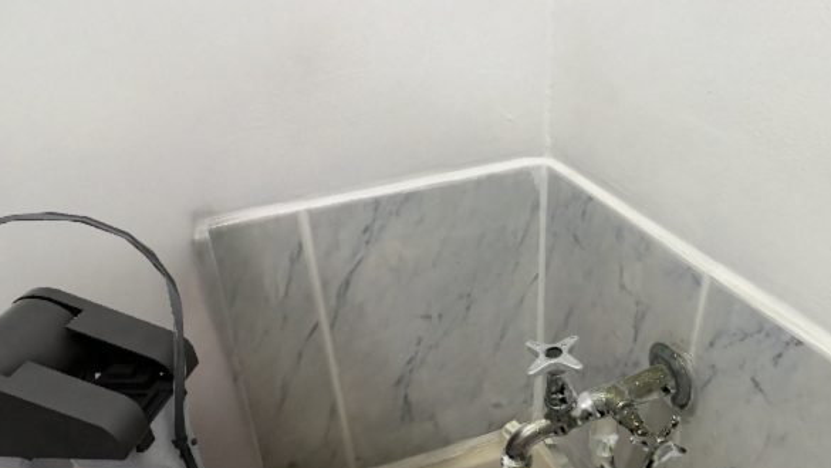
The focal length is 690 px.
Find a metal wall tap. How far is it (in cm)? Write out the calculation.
Position in the image: (573, 414)
Opposite edges: (508, 439), (693, 387)
Size in pixels = √((693 - 508)² + (439 - 387)²) = 192 px
Physical size ≈ 14.9 cm
Depth = focal length · physical size / size in pixels = 690 · 14.9 / 192 = 53.5 cm
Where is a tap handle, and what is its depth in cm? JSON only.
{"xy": [560, 357], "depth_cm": 50.1}
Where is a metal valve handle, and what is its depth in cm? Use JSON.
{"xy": [658, 445], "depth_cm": 48.7}
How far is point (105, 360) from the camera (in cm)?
46.2
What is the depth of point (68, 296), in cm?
44.6
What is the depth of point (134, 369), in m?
0.446
